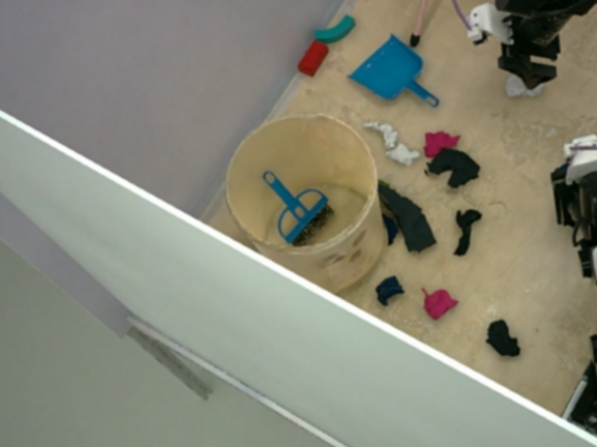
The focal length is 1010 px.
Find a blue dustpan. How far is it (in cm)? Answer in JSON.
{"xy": [389, 58], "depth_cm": 187.9}
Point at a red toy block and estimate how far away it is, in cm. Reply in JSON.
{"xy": [310, 62], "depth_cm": 187.6}
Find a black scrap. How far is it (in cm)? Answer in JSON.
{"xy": [460, 173], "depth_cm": 176.2}
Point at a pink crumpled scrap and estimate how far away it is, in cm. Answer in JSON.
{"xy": [438, 142], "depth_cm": 178.1}
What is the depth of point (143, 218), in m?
0.90
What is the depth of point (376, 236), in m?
1.65
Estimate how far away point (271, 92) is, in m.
1.89
